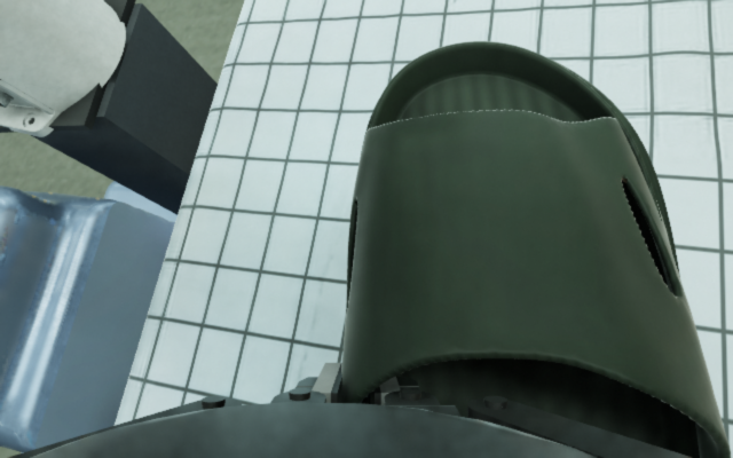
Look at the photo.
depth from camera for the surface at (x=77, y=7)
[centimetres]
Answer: 45.1
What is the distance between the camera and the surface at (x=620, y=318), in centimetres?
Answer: 11.2
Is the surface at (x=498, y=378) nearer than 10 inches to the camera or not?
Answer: Yes
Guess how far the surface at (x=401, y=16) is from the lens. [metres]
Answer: 0.407
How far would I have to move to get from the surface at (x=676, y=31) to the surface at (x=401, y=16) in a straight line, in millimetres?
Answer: 207
